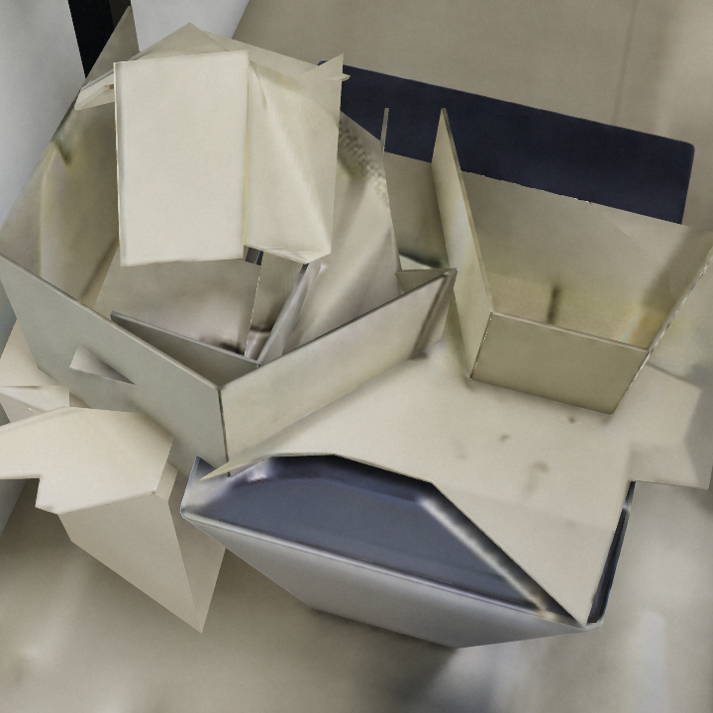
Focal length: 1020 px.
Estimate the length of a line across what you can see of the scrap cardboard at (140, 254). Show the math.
Real span ≈ 25.4 cm
Edge pixels: (19, 324), (337, 143)
Span in the image = sqrt((337 - 19)^2 + (324 - 143)^2) = 366 px
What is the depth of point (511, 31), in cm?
147.4
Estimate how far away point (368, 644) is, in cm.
102.4
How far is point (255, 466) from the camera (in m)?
0.687
